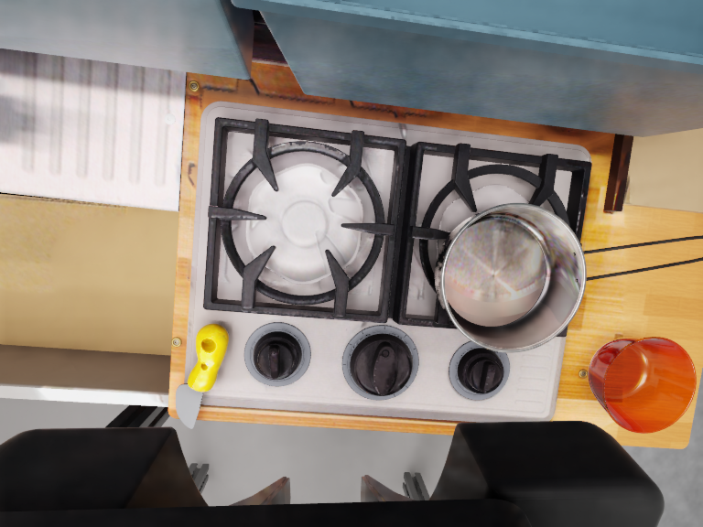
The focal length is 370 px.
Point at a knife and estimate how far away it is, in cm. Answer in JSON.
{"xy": [213, 358], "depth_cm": 27.2}
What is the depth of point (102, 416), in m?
0.820
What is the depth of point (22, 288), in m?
0.371
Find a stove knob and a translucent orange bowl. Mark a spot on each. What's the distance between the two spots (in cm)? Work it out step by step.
Stove knob: at (479, 365), depth ≈ 29.4 cm
Translucent orange bowl: at (633, 366), depth ≈ 32.1 cm
Gap in the image plane ≈ 14.2 cm
Depth gap = 32.1 − 29.4 = 2.7 cm
Distance = √(gap in the image plane² + depth gap²) = √(14.2² + 2.7²) = 14.5 cm
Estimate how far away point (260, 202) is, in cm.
27.5
